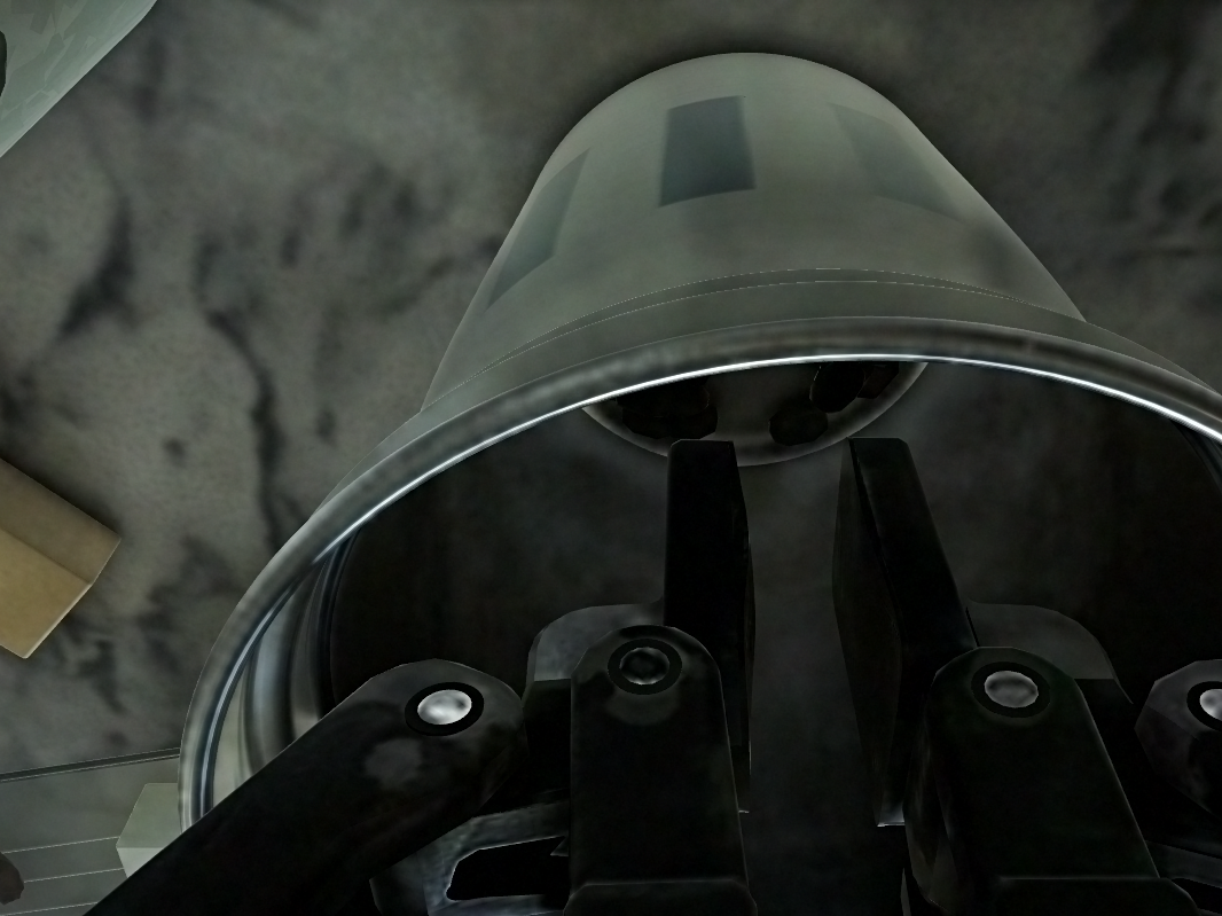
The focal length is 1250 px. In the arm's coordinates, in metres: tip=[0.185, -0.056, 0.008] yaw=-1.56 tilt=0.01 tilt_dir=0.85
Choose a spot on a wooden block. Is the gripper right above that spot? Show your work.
Wooden block: pixel (8, 519)
Going straight down, the gripper lands at: (748, 274)
Error right in the picture ≈ -0.126 m
Error up in the picture ≈ -0.044 m
Picture right, in the arm's axes = (cos(yaw), sin(yaw)) = (cos(-1.56), sin(-1.56)) = (0.011, -1.000)
Picture up, in the arm's axes = (-sin(yaw), cos(yaw)) = (1.000, 0.011)
Move = error right × picture right + error up × picture up = -0.126 × (0.011, -1.000) + (-0.044) × (1.000, 0.011) = (-0.045, 0.126) m
Target = tip + move = (0.185, -0.056) + (-0.045, 0.126) = (0.140, 0.070) m
Length of the move = √((-0.045)² + 0.126²) = 0.134 m
Lined up (within 0.02 m)? 0.134 ≥ 0.02, so no
